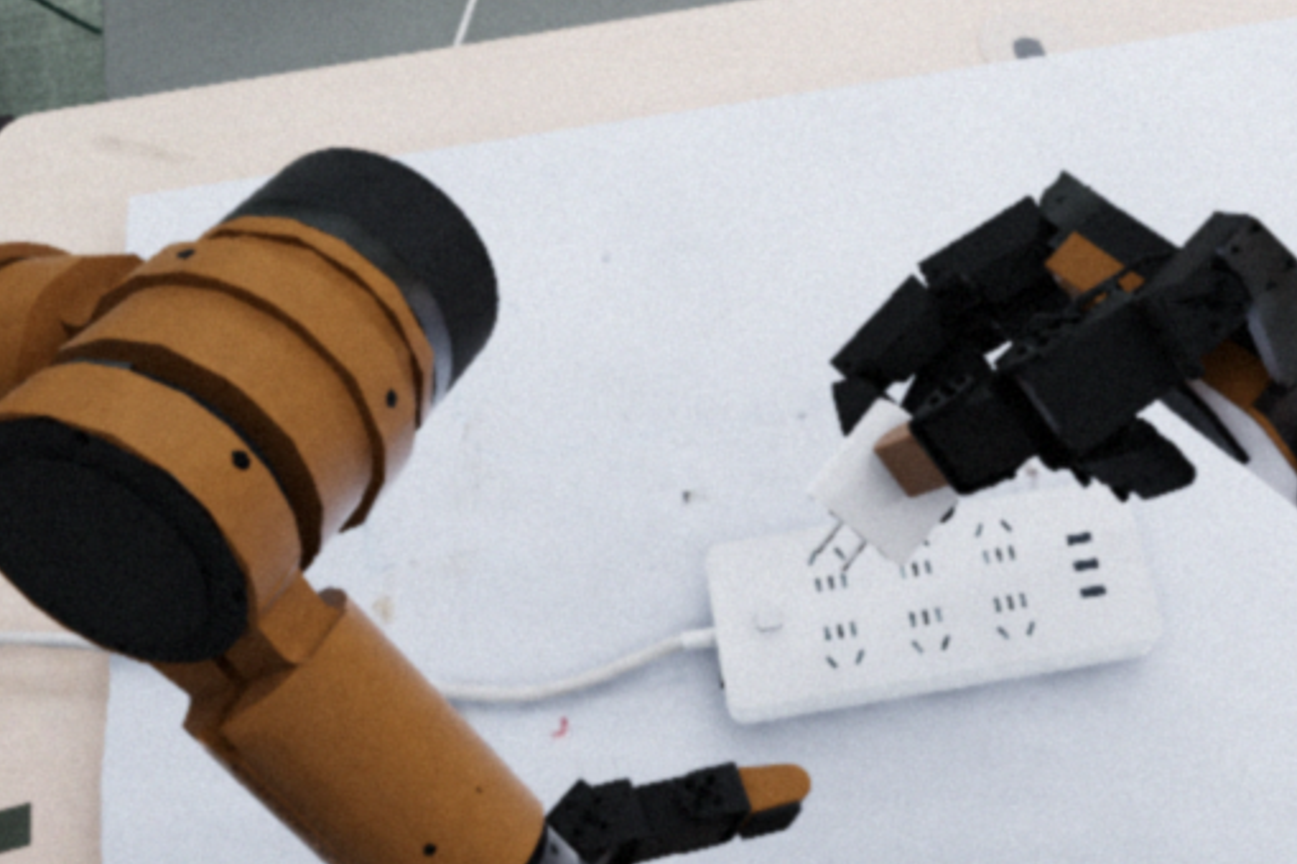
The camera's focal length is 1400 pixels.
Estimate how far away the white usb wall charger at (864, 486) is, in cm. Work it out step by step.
Physical size ≈ 4.8 cm
Edge pixels: (830, 459), (927, 535)
Apparent size = √((927 − 830)² + (535 − 459)²) = 123 px
Distance = focal length × physical size / apparent size = 1400 × 4.8 / 123 = 54.6 cm
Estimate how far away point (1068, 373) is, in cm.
45.7
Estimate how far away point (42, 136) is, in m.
0.856
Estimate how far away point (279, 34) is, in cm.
170.4
